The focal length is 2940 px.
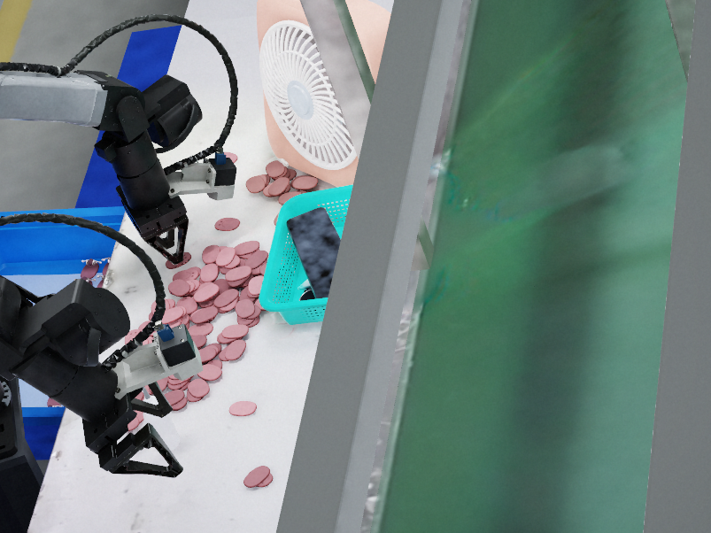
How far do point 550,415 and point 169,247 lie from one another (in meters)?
0.644

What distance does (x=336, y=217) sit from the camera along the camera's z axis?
3.719m

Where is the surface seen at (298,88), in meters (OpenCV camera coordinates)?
(-0.072, -0.225, 3.716)

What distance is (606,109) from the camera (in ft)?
12.299

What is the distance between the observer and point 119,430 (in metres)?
2.956

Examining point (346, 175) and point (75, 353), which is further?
point (346, 175)

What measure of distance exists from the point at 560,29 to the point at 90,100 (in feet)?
2.318

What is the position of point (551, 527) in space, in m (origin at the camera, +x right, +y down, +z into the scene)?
(0.215, 0.286, 3.230)

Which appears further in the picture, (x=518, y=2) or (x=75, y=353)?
(x=518, y=2)

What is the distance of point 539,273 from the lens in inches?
139.75

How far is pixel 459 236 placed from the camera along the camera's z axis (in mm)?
3643

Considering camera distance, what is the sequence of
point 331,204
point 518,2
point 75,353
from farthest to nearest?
1. point 518,2
2. point 331,204
3. point 75,353

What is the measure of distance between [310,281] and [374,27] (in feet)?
1.067

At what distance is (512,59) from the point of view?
3883 mm

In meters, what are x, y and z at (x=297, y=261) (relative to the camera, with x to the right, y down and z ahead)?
(-0.072, -0.006, 3.689)

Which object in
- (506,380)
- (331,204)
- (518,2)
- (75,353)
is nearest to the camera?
(75,353)

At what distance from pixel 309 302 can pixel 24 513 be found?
482mm

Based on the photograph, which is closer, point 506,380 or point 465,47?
point 506,380

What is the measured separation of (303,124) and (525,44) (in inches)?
13.71

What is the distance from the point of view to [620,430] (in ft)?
10.863

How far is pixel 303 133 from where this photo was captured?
147.99 inches

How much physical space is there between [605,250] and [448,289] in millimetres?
196

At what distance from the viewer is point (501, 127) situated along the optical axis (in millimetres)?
3783
